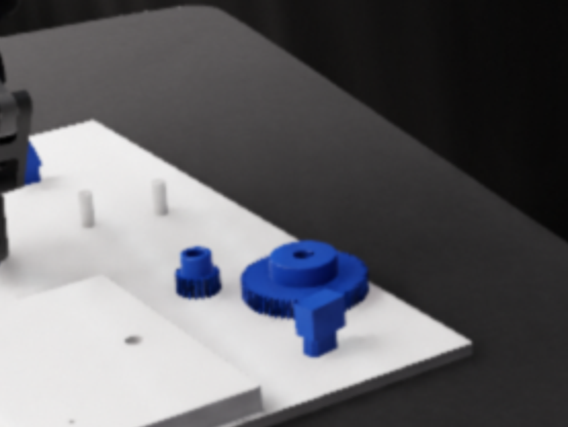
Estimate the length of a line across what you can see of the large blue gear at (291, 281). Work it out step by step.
Real size ≈ 6.2 cm
Edges: (241, 289), (367, 269)
Size in the image = √((367 − 241)² + (289 − 269)²) = 128 px
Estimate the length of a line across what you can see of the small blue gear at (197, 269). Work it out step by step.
Real size ≈ 2.7 cm
Edges: (197, 246), (197, 299)
Size in the image = 299 − 246 = 53 px
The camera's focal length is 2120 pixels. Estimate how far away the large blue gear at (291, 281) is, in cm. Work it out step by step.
Depth = focal length × real size ÷ size in the image = 2120 × 6.2 ÷ 128 = 102.7 cm
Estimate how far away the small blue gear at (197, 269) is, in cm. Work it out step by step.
Depth = focal length × real size ÷ size in the image = 2120 × 2.7 ÷ 53 = 108.0 cm
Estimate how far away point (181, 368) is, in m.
0.94
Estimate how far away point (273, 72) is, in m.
1.36
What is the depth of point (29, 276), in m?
1.07
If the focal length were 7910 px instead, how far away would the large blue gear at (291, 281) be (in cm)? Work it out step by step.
Depth = focal length × real size ÷ size in the image = 7910 × 6.2 ÷ 128 = 383.1 cm
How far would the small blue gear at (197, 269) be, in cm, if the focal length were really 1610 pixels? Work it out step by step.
Depth = focal length × real size ÷ size in the image = 1610 × 2.7 ÷ 53 = 82.0 cm
